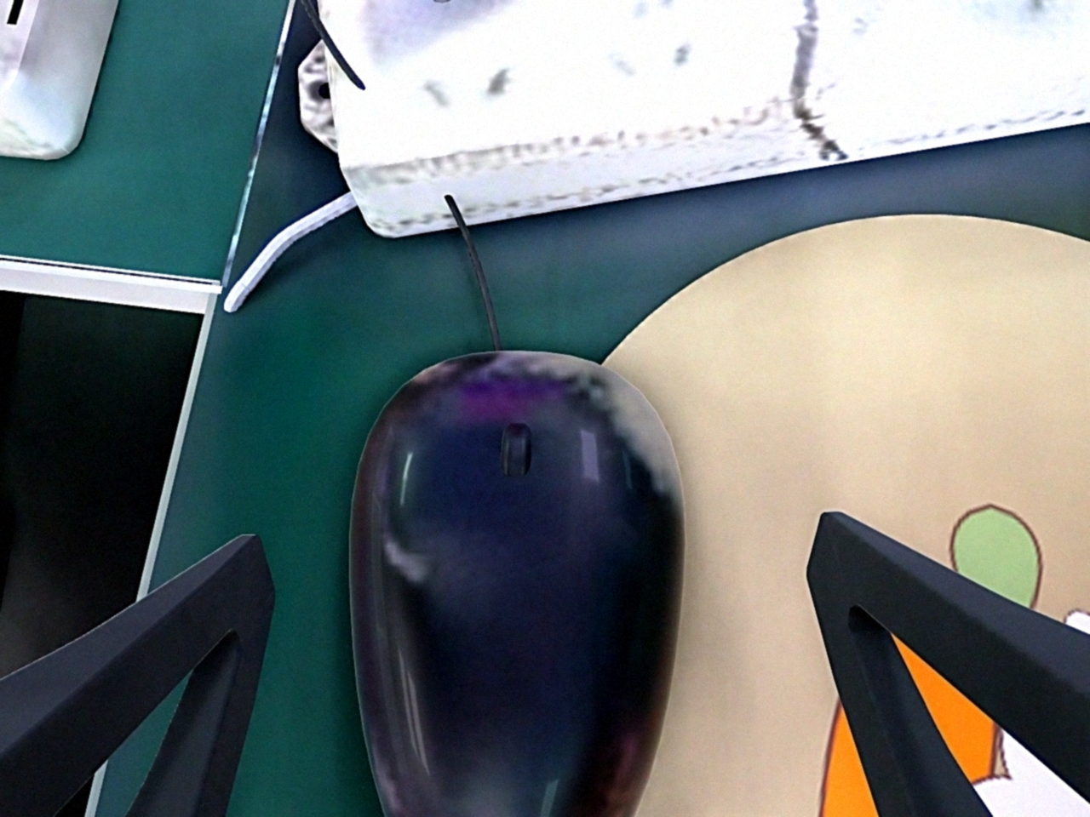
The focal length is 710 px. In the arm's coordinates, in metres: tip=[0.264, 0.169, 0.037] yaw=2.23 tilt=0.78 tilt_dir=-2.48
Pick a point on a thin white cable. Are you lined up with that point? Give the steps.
Thin white cable: at (311, 221)
Where the gripper would land if it went straight down: (540, 556)
Gap right in the image ≈ -0.051 m
Gap up in the image ≈ 0.079 m
Image right, in the arm's axes = (cos(yaw), sin(yaw)) = (cos(2.23), sin(2.23)) = (-0.612, 0.790)
Image up, in the arm's axes = (-sin(yaw), cos(yaw)) = (-0.790, -0.612)
Move = gap right × image right + gap up × image up = -0.051 × (-0.612, 0.790) + 0.079 × (-0.790, -0.612) = (-0.031, -0.089) m
New position = tip + move = (0.264, 0.169) + (-0.031, -0.089) = (0.233, 0.080) m
Distance to move = √((-0.031)² + (-0.089)²) = 0.094 m
Lined up (within 0.02 m)? 0.094 ≥ 0.02, so no
